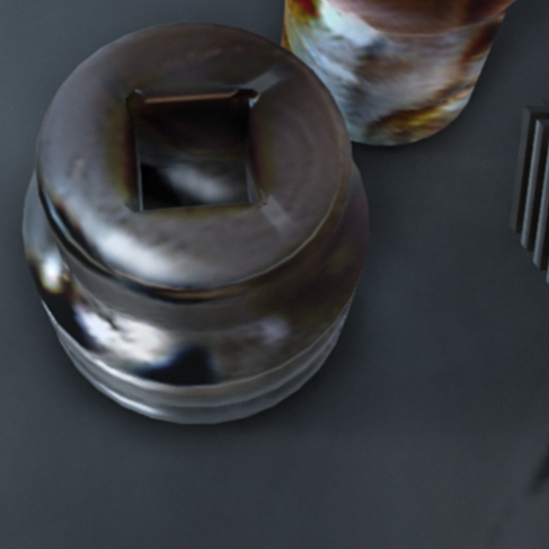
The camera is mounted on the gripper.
1. State how much farther from the camera the surface at (2, 49) is than the shiny metal cylinder at (152, 290).
0.055 meters behind.
2. Could you estimate how far the surface at (273, 107) is from the camera?
I'd say 0.115 meters.
3. Is the surface at (325, 289) farther from the camera than the surface at (466, 421), or is it the other way around?
the surface at (466, 421)
4. How far does the surface at (455, 381) lie from the point of view of this shot?
About 0.145 meters.
